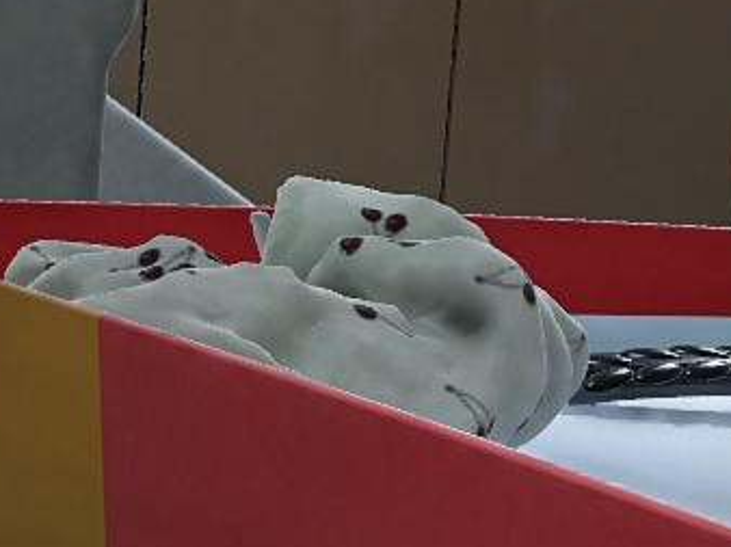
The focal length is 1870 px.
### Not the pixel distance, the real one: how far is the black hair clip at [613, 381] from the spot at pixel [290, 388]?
Around 17.5 cm

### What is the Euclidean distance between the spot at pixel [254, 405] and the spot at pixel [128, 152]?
Around 72.3 cm

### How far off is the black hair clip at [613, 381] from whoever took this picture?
Around 32.2 cm

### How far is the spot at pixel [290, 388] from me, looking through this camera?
Around 15.4 cm

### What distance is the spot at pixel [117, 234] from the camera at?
Around 34.3 cm

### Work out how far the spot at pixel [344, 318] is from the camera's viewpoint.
Around 23.0 cm

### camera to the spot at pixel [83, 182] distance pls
Around 67.6 cm

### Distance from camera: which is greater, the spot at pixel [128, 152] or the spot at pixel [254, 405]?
The spot at pixel [128, 152]

